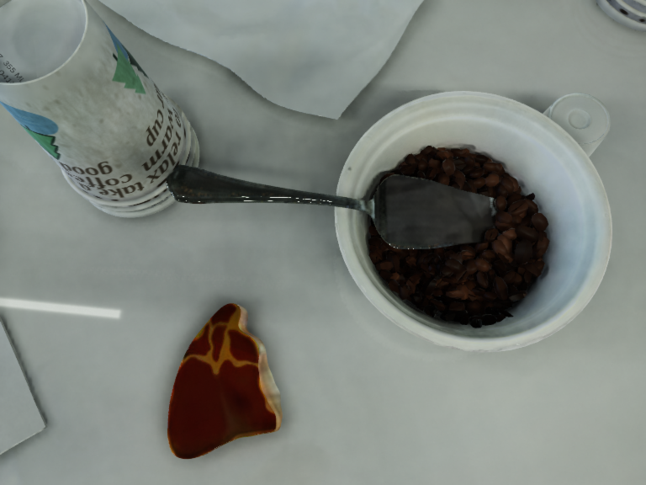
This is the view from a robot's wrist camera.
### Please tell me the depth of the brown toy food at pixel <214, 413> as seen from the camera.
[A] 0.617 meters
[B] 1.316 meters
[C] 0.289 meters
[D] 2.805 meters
[C]

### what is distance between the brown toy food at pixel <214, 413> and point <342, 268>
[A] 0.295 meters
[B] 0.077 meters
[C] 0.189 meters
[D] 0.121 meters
[D]

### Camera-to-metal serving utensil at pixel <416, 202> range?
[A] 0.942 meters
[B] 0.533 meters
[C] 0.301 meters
[C]

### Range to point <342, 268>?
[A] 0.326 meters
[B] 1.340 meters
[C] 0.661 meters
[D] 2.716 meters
[A]

